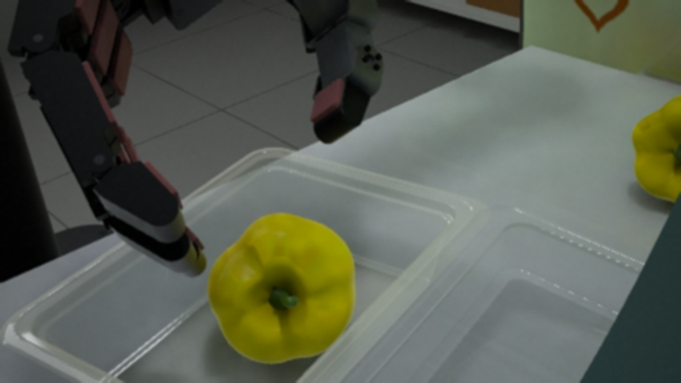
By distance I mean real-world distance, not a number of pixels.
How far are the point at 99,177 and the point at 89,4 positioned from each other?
0.078 m

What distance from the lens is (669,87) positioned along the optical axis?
72.8cm

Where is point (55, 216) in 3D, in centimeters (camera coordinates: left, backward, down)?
(68.0, -206.3, 5.9)

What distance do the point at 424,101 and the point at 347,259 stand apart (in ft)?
1.035

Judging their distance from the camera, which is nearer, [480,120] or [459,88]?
[480,120]

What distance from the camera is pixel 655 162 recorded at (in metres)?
0.559

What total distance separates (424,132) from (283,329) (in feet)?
0.958

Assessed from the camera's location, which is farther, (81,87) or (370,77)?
(370,77)

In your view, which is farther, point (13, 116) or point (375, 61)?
point (13, 116)

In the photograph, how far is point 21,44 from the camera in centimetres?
34.1

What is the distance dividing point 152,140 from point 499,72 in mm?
1716

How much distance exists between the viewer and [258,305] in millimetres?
446

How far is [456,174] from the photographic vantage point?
63.2 cm

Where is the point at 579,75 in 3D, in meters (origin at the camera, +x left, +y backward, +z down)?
(-0.210, -0.762, -0.102)

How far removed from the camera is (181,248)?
1.175 ft

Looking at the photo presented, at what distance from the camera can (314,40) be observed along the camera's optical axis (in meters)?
0.494

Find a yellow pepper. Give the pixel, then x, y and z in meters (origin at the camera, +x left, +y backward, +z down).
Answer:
[286,259], at (0.027, -0.437, 0.035)

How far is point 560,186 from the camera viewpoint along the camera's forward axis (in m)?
0.607
